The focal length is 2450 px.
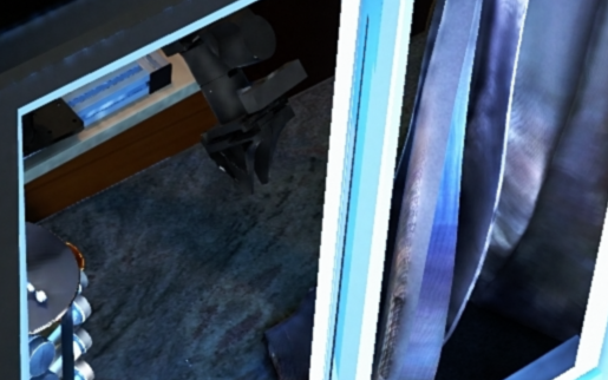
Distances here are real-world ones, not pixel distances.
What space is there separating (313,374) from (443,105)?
306 millimetres

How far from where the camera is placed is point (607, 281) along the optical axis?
2813mm

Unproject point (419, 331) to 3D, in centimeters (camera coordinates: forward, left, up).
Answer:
(283.2, -13.4, -16.3)

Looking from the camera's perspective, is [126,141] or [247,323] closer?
[247,323]

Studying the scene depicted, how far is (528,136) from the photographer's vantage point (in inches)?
108.44

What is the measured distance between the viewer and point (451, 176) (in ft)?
8.581

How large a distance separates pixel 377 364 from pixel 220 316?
40.4 centimetres

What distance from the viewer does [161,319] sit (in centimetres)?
311.6

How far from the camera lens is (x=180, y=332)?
10.181 feet

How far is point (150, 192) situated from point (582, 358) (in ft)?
2.217

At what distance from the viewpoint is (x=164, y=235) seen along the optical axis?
321.7cm

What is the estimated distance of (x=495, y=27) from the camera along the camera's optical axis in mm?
2599

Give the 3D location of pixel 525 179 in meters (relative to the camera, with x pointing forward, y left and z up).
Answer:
(2.813, -0.255, 0.012)

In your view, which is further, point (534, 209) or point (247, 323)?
point (247, 323)

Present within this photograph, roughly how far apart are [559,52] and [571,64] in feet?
0.067

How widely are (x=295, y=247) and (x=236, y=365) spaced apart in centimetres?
21.8

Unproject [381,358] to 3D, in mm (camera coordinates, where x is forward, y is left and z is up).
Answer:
(2758, -88, -189)

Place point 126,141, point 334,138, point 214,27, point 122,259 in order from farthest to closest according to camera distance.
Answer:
point 126,141 → point 122,259 → point 214,27 → point 334,138

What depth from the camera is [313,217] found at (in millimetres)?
3257

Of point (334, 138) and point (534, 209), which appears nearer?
point (334, 138)

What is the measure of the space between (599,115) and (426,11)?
49.65 inches

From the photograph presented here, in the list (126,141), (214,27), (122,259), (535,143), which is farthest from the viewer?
(126,141)

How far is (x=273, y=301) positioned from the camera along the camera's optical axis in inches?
123.98
